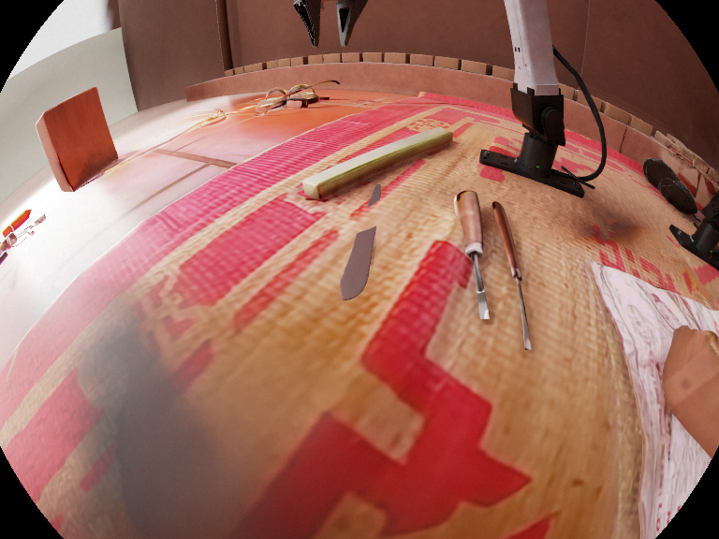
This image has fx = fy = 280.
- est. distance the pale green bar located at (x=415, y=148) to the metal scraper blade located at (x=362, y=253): 25.0 centimeters
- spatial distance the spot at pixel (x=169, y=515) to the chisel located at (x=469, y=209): 35.8 centimeters
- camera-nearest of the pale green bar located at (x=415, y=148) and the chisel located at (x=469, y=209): The chisel
